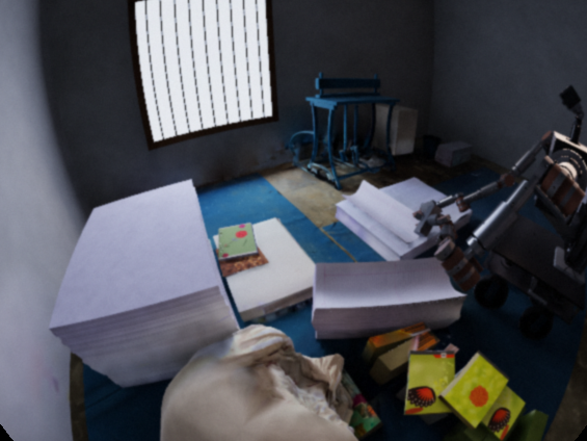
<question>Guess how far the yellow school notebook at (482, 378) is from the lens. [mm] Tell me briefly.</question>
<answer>Close to 523 mm.</answer>
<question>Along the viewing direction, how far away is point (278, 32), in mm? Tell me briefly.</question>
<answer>1762 mm.</answer>
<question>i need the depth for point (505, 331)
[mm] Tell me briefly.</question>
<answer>Maybe 808 mm.</answer>
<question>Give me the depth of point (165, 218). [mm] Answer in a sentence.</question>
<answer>I'd say 910 mm.</answer>
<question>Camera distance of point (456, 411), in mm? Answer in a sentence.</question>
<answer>Its depth is about 466 mm.</answer>
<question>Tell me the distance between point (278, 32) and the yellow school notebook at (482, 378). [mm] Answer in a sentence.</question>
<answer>That's roughly 2595 mm.</answer>
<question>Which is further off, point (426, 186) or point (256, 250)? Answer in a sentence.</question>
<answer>Point (426, 186) is further.</answer>
